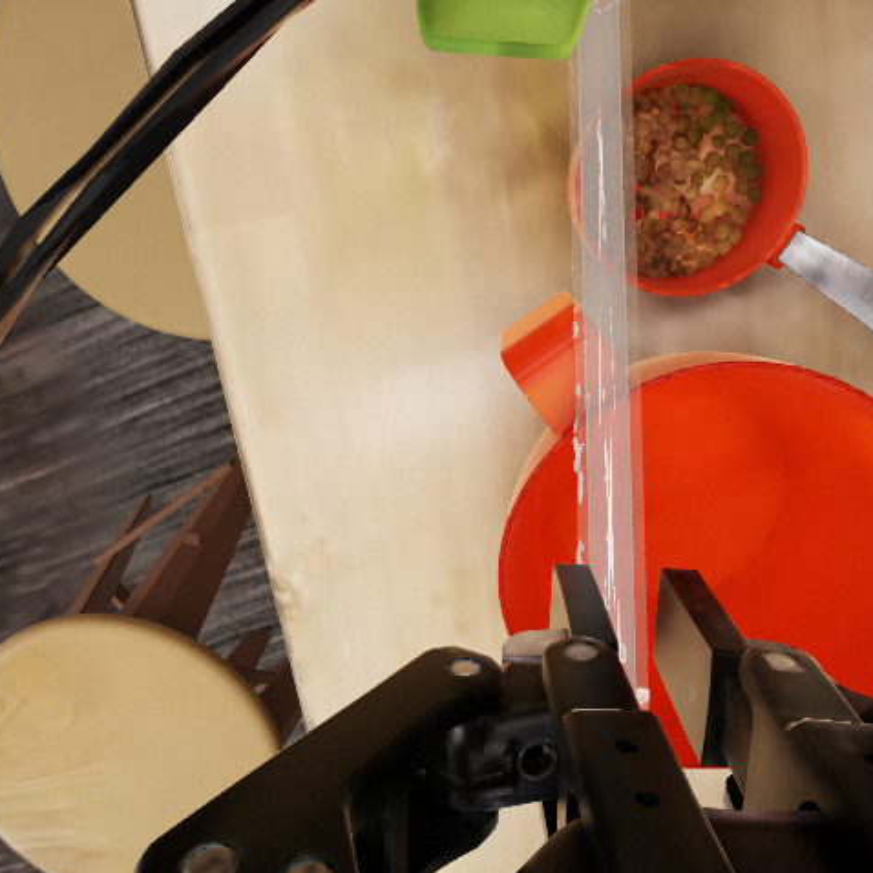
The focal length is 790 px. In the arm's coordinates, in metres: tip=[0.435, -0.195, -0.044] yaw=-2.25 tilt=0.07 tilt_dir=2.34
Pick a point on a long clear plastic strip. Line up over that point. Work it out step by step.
Long clear plastic strip: pixel (596, 73)
Going straight down, the gripper lands at: (586, 516)
Offset right in the picture ~ 0.000 m
Offset up in the picture ~ 0.118 m
Picture right, in the arm's axes = (cos(yaw), sin(yaw)) = (cos(-2.25), sin(-2.25)) = (-0.628, -0.778)
Picture up, in the arm's axes = (-sin(yaw), cos(yaw)) = (0.778, -0.628)
Move = offset right * picture right + offset up * picture up = 0.000 * (-0.628, -0.778) + 0.118 * (0.778, -0.628) = (0.092, -0.074) m
Goal = tip + move = (0.435, -0.195) + (0.092, -0.074) = (0.527, -0.269) m
Length of the move = sqrt(0.092**2 + (-0.074)**2) = 0.118 m
Lined up already (within 0.02 m)? 0.118 >= 0.02, so no
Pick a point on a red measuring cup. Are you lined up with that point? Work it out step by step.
Red measuring cup: pixel (780, 189)
Going straight down, the gripper lands at: (586, 516)
Offset right in the picture ~ 0.069 m
Offset up in the picture ~ 0.088 m
Picture right, in the arm's axes = (cos(yaw), sin(yaw)) = (cos(-2.25), sin(-2.25)) = (-0.628, -0.778)
Picture up, in the arm's axes = (-sin(yaw), cos(yaw)) = (0.778, -0.628)
Move = offset right * picture right + offset up * picture up = 0.069 * (-0.628, -0.778) + 0.088 * (0.778, -0.628) = (0.025, -0.109) m
Goal = tip + move = (0.435, -0.195) + (0.025, -0.109) = (0.460, -0.304) m
Length of the move = sqrt(0.025**2 + (-0.109)**2) = 0.112 m
Lined up (within 0.02 m)? 0.112 >= 0.02, so no
